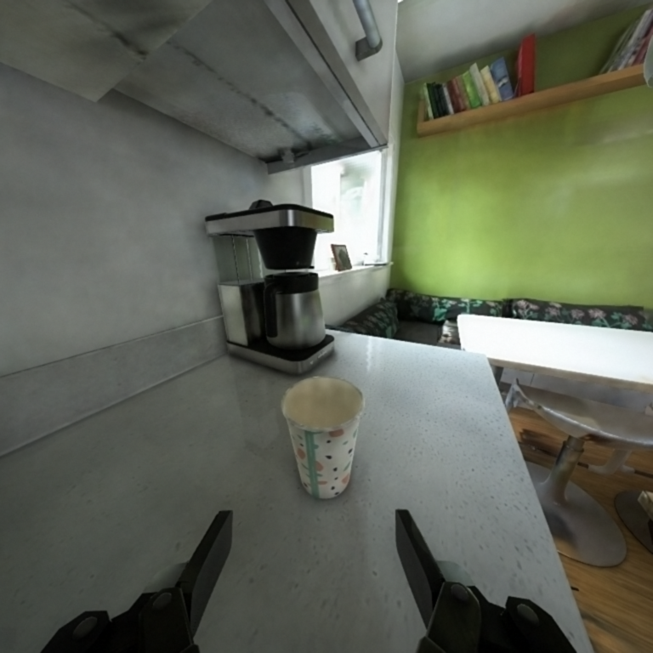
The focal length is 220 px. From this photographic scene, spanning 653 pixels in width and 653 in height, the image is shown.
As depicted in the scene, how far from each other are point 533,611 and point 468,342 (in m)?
1.183

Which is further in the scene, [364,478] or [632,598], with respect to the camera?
[632,598]

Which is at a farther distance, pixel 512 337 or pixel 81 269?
pixel 512 337

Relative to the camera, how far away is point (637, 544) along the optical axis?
897 millimetres

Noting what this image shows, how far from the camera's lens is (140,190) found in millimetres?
410

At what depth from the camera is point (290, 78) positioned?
350 millimetres

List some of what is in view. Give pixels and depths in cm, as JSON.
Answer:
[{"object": "coffee filter basket", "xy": [292, 244], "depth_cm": 44.0}, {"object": "stool", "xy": [587, 526], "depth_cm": 93.2}, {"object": "cabinet door", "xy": [346, 32], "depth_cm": 28.3}, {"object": "white speckled paper cup", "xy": [324, 426], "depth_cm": 28.7}, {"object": "coffee maker", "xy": [239, 278], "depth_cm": 49.5}, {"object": "steel coffee carafe", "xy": [297, 324], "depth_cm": 49.5}]

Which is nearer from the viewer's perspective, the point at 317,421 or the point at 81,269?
the point at 317,421

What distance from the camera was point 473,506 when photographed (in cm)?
22.9

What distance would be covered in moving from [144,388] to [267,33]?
60.8 cm

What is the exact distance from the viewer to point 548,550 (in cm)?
19.4

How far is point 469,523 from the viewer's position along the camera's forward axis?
215mm

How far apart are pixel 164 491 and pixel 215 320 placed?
0.386 metres

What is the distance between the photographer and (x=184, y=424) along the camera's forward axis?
1.147 feet

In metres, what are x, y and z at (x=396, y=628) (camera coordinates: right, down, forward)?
(0.051, 0.218, 0.156)

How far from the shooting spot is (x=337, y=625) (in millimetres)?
158

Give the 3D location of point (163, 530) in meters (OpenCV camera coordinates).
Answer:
(-0.162, 0.203, 0.214)
